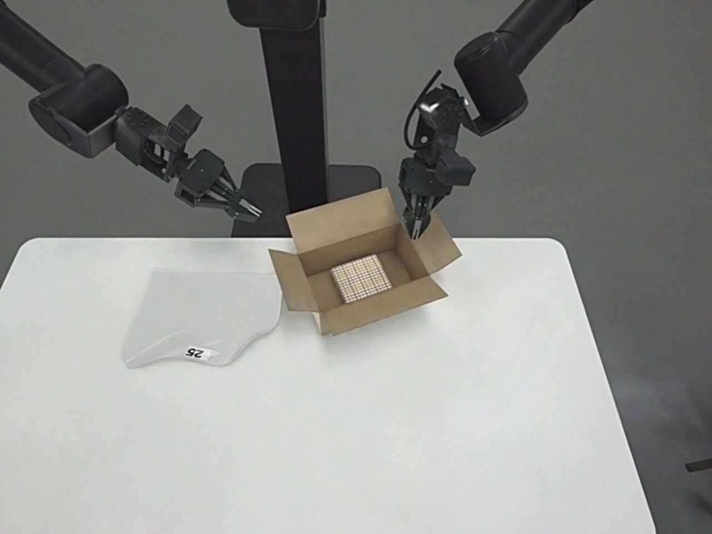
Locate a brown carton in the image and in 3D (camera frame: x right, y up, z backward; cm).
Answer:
(334, 226), at (-4.2, 7.9, -83.8)

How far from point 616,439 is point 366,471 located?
44.3 cm

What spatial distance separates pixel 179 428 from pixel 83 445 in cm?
15.8

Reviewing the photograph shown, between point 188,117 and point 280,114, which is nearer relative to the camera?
point 188,117

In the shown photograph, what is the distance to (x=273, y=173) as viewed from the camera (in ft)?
5.86

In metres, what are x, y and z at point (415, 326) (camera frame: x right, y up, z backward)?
(0.119, -0.118, -0.859)

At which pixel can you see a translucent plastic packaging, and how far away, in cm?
(188,319), 84.7 cm

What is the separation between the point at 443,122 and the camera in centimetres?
63.8

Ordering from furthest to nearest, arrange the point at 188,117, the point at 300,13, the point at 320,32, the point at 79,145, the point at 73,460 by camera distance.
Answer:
1. the point at 320,32
2. the point at 300,13
3. the point at 73,460
4. the point at 79,145
5. the point at 188,117

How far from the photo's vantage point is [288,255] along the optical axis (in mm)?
795

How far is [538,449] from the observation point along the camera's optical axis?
0.74 m

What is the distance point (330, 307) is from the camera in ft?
2.85

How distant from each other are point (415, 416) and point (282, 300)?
34.2 cm

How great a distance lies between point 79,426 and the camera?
745mm

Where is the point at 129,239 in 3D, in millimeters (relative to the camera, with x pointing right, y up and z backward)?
(-496, 60, -949)

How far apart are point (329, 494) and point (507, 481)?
0.29 meters

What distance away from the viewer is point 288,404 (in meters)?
0.77

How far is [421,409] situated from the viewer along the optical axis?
775 mm

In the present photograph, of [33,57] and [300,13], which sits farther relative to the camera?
[300,13]
